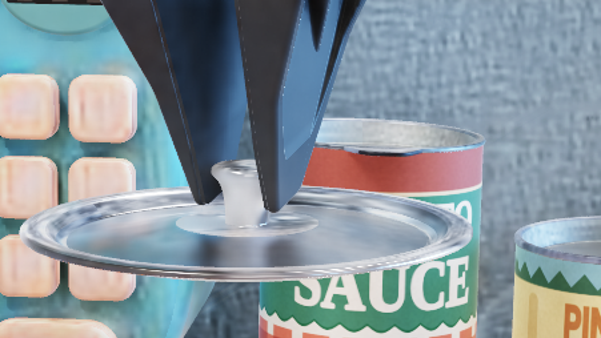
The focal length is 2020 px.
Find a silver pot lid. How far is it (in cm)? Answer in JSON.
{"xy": [263, 248], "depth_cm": 42.2}
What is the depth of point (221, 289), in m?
0.69
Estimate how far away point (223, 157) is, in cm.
44.6
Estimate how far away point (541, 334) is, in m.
0.57
